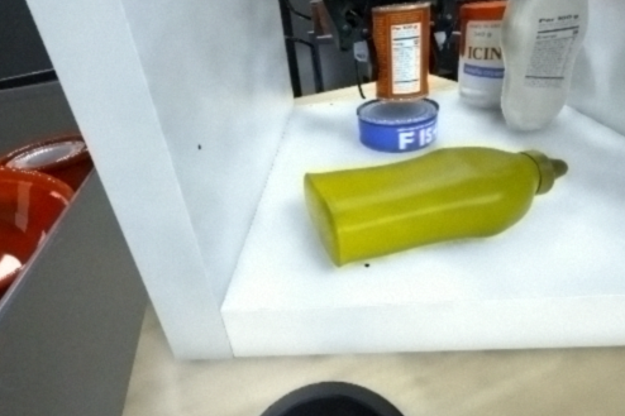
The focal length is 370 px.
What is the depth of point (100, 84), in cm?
15.1
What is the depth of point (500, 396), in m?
0.186
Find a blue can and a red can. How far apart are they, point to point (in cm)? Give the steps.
Blue can: at (420, 118), depth ≈ 34.7 cm
Red can: at (411, 37), depth ≈ 32.8 cm
Difference in the image plane ≈ 7.2 cm
Depth difference = 34.7 − 32.8 = 1.9 cm
Straight-line distance = √(difference in the image plane² + depth difference²) = √(7.2² + 1.9²) = 7.4 cm
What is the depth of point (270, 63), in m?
0.402
